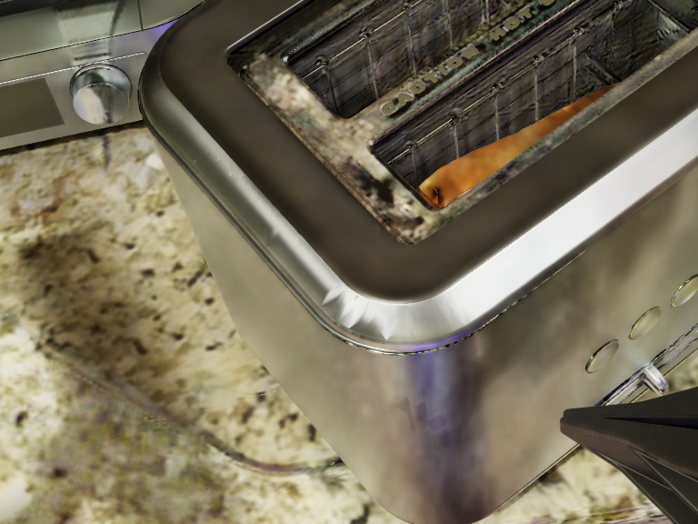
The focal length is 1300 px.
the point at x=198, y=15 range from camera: 20 inches
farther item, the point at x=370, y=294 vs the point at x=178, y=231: the point at x=178, y=231
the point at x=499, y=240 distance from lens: 17 inches
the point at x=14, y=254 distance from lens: 28 inches
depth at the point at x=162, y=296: 27 inches
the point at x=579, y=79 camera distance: 22 inches
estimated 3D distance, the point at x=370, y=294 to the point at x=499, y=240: 2 inches
